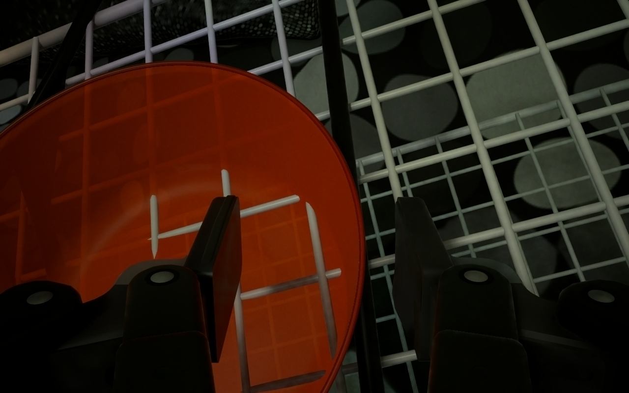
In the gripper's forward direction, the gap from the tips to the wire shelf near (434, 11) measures 0.070 m.
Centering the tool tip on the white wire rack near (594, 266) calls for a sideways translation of 0.159 m right.
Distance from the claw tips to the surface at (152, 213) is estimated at 0.072 m.
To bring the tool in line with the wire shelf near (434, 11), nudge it right.
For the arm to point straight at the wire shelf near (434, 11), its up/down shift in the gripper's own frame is 0.048 m up.
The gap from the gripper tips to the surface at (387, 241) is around 0.407 m.
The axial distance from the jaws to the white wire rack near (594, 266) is 0.155 m.
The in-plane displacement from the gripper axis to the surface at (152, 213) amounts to 0.055 m left and 0.015 m down.
